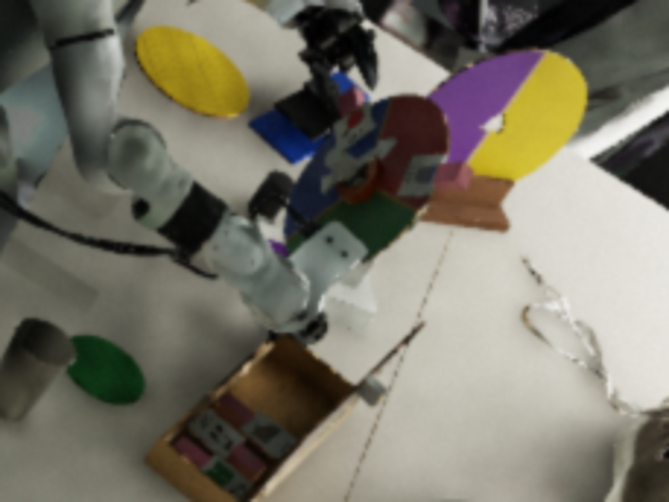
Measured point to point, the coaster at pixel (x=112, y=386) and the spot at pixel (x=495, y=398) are 0.49 meters apart.
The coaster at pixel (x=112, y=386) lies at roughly 4.45 meters from the camera.
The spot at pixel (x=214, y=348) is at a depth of 4.59 meters.
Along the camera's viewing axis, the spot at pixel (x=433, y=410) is 4.70 meters out.
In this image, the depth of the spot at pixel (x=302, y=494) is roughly 4.49 meters.
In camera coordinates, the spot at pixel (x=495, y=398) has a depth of 4.77 meters.
